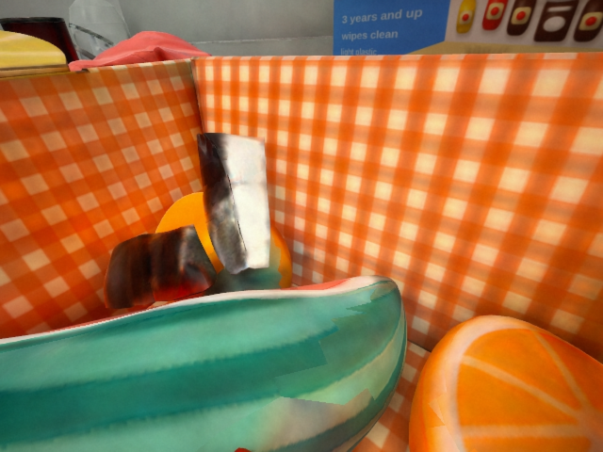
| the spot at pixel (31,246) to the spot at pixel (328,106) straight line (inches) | 4.2 |
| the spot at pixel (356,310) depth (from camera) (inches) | 2.7 |
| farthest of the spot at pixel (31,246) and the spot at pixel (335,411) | spot at pixel (31,246) |
